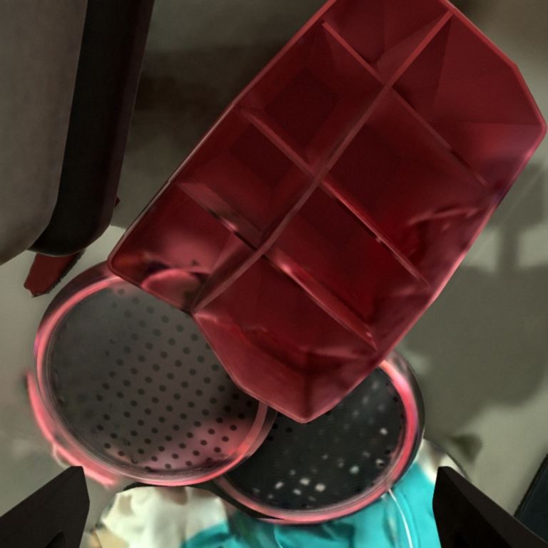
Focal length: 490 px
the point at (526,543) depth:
3.5 in
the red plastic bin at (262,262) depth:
15.1 in
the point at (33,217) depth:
8.0 in
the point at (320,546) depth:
18.3 in
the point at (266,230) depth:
10.7 in
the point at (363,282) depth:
12.8 in
